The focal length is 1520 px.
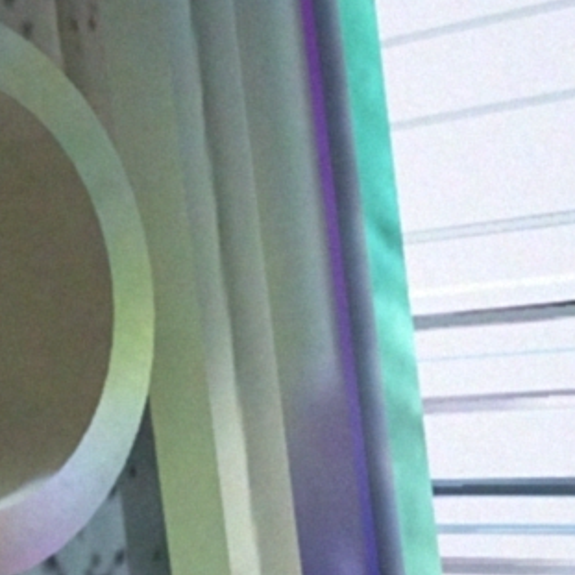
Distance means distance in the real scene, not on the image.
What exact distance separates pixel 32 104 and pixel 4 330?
0.052 m

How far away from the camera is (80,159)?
28.4cm

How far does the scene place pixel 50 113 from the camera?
0.913 ft

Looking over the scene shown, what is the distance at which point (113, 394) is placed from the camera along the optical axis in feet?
0.935

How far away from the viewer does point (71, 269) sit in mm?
293

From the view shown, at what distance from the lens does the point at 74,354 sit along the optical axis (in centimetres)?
29.1

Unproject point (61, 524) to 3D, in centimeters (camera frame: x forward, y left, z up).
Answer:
(27.0, 4.1, -4.3)

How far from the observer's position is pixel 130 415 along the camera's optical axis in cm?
28.8

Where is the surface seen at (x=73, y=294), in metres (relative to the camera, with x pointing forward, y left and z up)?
(0.294, 0.042, -0.001)

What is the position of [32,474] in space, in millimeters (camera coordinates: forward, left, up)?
(274, 47, -34)

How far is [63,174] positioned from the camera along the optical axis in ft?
0.935

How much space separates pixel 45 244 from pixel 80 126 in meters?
0.026

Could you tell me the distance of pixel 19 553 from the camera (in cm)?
26.1

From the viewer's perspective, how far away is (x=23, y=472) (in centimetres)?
27.6
